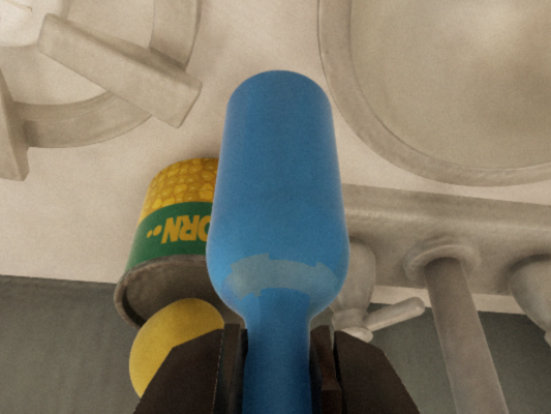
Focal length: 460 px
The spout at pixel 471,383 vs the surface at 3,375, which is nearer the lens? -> The spout at pixel 471,383
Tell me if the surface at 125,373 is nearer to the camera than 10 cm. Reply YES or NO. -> NO
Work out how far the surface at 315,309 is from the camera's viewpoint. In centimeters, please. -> ~9.2 cm
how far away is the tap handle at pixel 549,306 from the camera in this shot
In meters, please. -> ~0.209 m
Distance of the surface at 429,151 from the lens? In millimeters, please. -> ~199 mm
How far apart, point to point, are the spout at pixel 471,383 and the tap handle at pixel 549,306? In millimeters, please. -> ~64 mm
